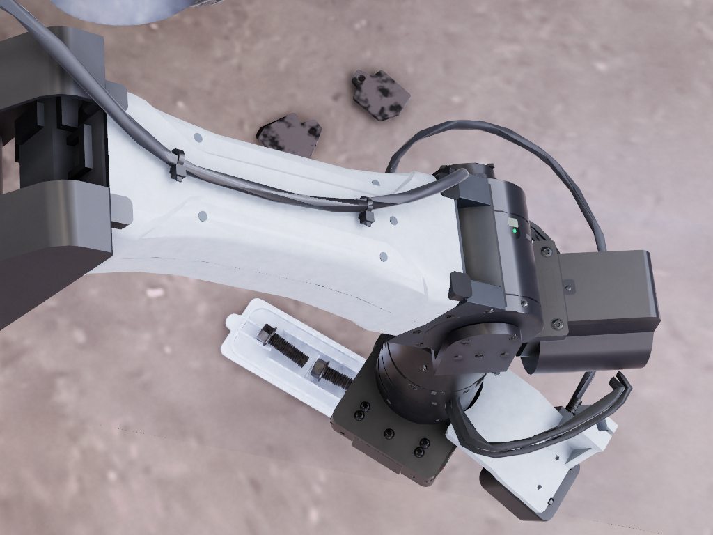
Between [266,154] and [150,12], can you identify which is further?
[150,12]

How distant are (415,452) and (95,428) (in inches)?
8.39

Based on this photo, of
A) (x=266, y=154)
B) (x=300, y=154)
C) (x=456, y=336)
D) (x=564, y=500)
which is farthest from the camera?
(x=300, y=154)

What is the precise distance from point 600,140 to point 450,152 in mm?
101

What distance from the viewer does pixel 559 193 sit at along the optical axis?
107.2 cm

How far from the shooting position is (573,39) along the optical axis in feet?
3.67

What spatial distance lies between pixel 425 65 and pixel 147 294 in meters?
0.24

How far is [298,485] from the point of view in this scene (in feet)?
3.23

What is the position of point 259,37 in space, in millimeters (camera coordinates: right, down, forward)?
(-65, -154, 1099)

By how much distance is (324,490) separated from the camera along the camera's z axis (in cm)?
98.6

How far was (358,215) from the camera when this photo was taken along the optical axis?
689mm

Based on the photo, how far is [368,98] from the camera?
1.08 metres

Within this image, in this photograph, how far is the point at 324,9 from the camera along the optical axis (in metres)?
1.11

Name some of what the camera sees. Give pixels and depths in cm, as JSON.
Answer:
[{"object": "bolt", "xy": [322, 368], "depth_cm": 99.8}]

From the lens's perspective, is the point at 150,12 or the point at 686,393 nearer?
the point at 150,12

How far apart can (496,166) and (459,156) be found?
2.5cm

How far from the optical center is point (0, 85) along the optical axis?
2.031 ft

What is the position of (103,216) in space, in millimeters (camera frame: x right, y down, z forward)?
(-92, -19, 599)
